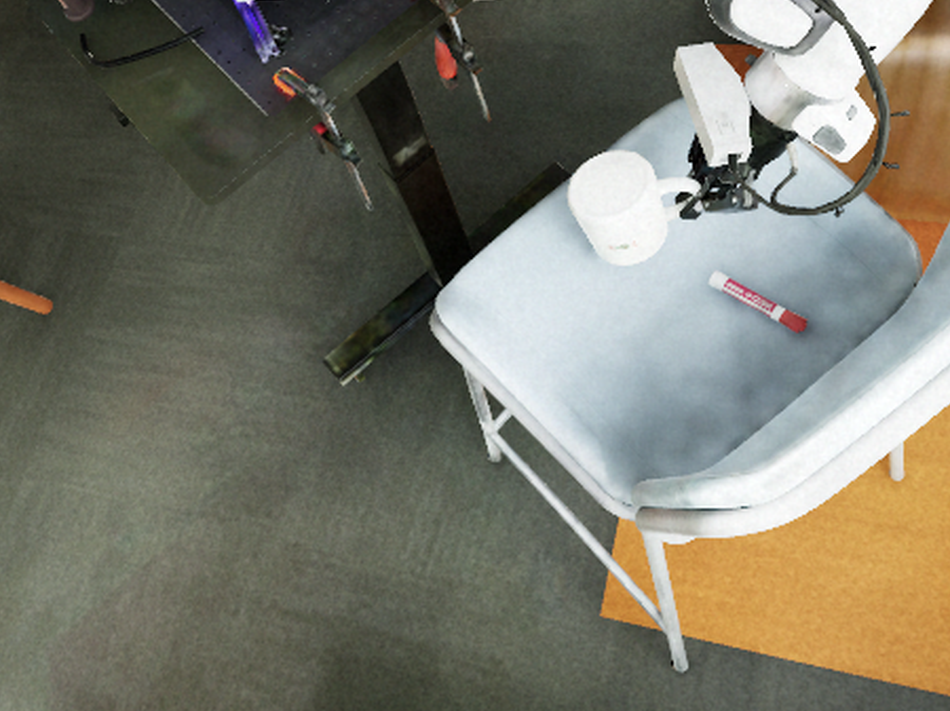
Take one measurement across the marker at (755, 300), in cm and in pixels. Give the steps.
True span ≈ 9.0 cm
Opposite edges: (711, 276), (781, 314)
Span in the image = √((781 − 711)² + (314 − 276)²) = 80 px
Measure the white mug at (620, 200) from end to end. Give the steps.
True span ≈ 12.8 cm
Opposite edges: (576, 171), (666, 231)
Span in the image = √((666 − 576)² + (231 − 171)²) = 108 px
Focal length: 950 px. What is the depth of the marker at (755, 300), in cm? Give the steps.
Depth = focal length × true span / span in the image = 950 × 9.0 / 80 = 106.9 cm
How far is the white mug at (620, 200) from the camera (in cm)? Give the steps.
Depth = focal length × true span / span in the image = 950 × 12.8 / 108 = 112.6 cm
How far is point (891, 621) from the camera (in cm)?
146.9
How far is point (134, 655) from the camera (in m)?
1.780
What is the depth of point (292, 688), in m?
1.675
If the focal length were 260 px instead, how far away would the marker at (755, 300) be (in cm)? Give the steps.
Depth = focal length × true span / span in the image = 260 × 9.0 / 80 = 29.2 cm
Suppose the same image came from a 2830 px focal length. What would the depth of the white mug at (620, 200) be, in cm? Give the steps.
Depth = focal length × true span / span in the image = 2830 × 12.8 / 108 = 335.4 cm
